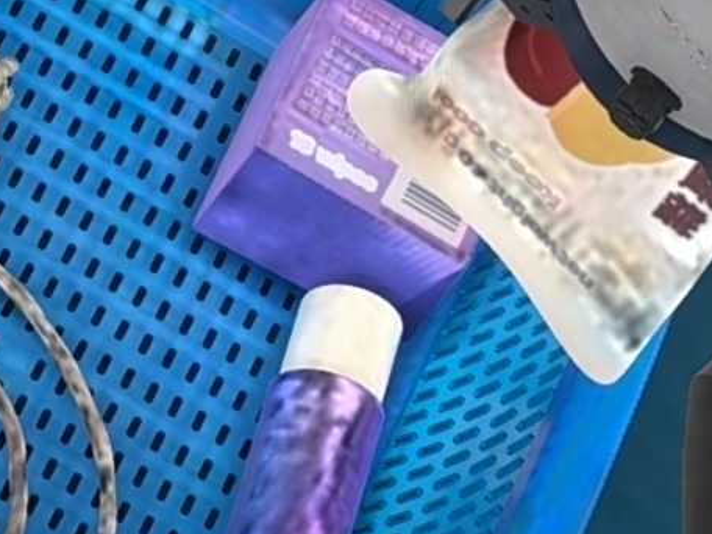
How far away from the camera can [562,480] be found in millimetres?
1015

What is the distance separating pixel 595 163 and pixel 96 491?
224mm

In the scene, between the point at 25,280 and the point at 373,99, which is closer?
the point at 373,99

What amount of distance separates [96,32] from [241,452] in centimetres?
12.7

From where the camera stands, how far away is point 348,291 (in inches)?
43.30

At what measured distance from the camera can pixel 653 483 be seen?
1.151 metres

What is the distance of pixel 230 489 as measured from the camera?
3.597 feet

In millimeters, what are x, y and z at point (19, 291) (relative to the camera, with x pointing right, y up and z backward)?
(-90, -6, -1083)

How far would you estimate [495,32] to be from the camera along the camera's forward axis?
0.913 meters

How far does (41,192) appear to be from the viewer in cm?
111.2

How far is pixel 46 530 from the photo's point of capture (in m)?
1.065

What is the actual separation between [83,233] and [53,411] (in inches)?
2.14

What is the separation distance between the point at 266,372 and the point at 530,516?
12.9 centimetres

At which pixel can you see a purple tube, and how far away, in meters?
(309, 422), 1.074 meters

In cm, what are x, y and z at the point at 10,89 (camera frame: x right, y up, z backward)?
(-9.3, 4.8, -109.7)

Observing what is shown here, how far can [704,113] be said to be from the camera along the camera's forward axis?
743 millimetres

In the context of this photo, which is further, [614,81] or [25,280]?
[25,280]
